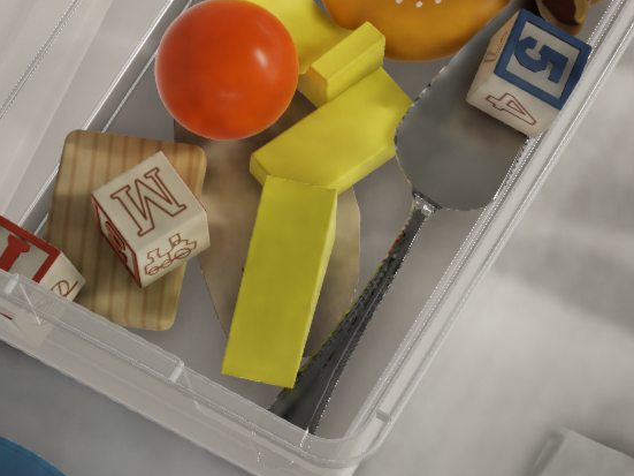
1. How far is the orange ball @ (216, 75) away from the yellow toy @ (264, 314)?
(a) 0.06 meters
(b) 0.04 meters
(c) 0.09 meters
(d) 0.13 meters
(c) 0.09 meters
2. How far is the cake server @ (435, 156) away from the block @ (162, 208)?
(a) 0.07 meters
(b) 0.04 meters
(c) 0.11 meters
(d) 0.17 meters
(c) 0.11 meters
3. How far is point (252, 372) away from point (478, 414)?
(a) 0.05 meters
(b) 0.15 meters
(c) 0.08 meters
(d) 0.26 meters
(c) 0.08 meters
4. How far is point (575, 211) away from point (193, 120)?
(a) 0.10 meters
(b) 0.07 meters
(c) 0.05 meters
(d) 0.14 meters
(d) 0.14 meters
